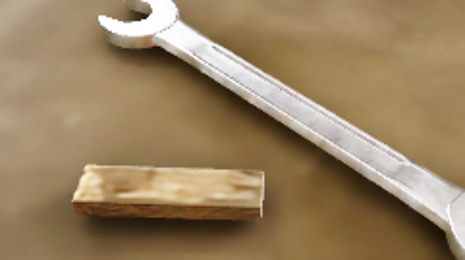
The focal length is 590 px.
The z-distance from the camera to the silver open end wrench @ (371, 156) is 0.201 metres.
The z-distance from the camera to the brown wooden block @ (118, 183) is 0.184 metres.
The length of the brown wooden block @ (118, 183) is about 0.057 metres.
